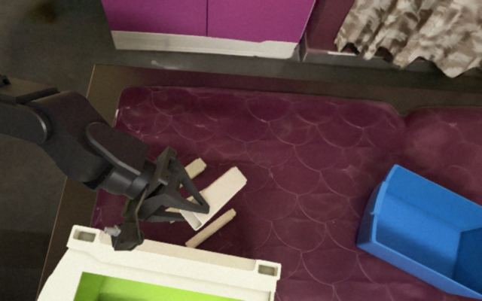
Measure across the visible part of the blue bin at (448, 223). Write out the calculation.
Actual size ~ 24.9 cm
Edge pixels: (412, 274), (453, 192)
Size in pixels = sqrt((453 - 412)**2 + (274 - 192)**2) = 92 px
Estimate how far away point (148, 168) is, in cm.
45.9
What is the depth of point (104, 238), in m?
0.564
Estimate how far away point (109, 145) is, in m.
0.424
